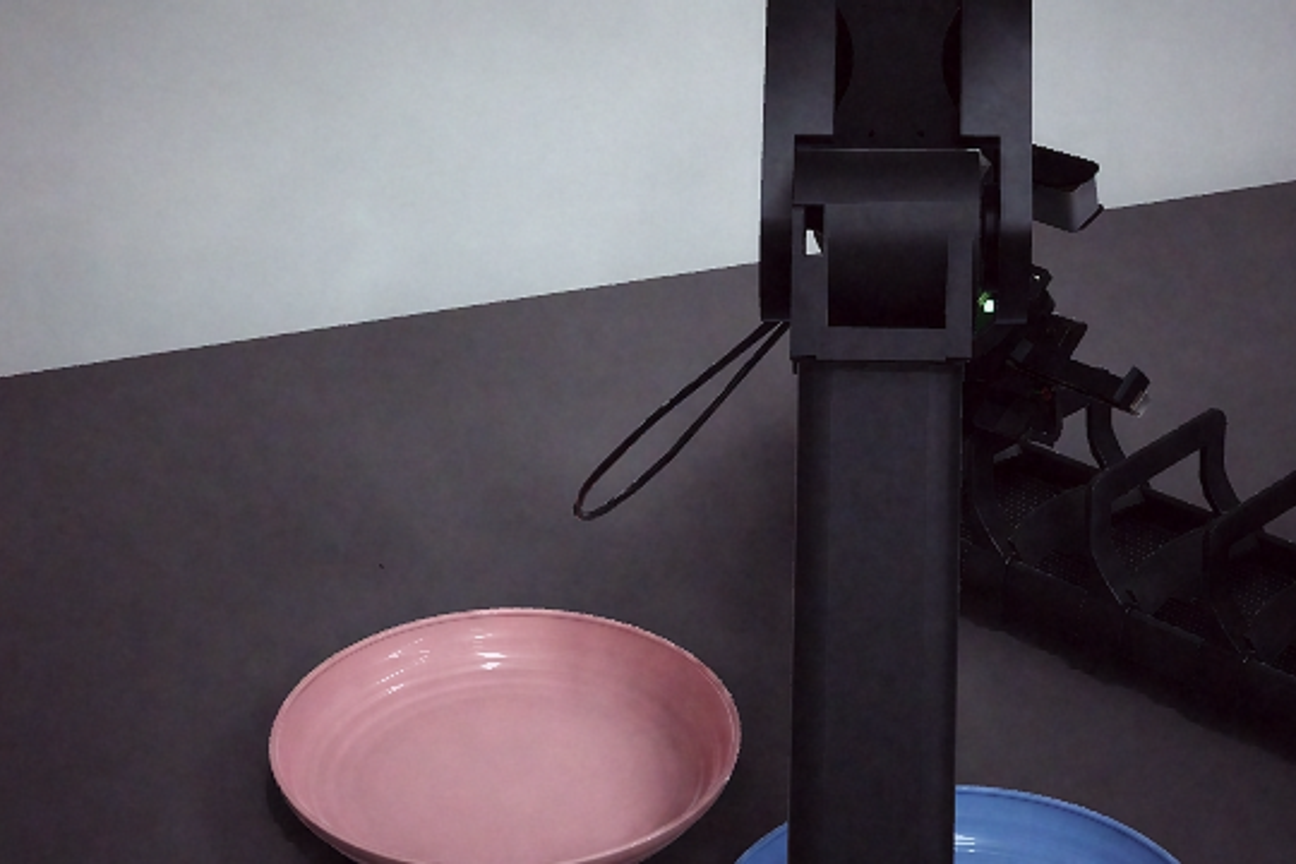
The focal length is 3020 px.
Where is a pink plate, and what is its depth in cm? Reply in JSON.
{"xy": [546, 786], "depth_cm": 128.2}
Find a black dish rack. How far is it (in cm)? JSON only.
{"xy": [1150, 577], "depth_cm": 136.1}
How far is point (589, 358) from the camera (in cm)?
165.5
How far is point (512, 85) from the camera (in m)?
1.668
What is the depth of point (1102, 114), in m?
1.813
